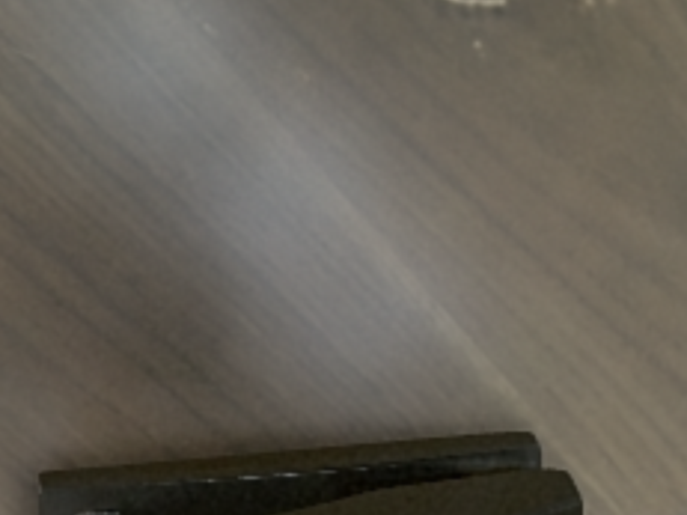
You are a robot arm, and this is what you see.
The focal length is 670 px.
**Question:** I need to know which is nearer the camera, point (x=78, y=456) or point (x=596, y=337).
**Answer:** point (x=78, y=456)

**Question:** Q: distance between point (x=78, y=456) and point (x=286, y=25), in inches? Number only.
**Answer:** 5.5

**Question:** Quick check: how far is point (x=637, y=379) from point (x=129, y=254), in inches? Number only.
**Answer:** 6.4

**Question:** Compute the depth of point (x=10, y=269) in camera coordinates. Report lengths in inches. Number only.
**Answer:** 6.9

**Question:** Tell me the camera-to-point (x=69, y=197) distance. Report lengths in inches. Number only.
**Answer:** 7.0

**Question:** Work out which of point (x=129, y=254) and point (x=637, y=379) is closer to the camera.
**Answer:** point (x=129, y=254)

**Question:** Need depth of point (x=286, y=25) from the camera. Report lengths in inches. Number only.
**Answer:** 7.5

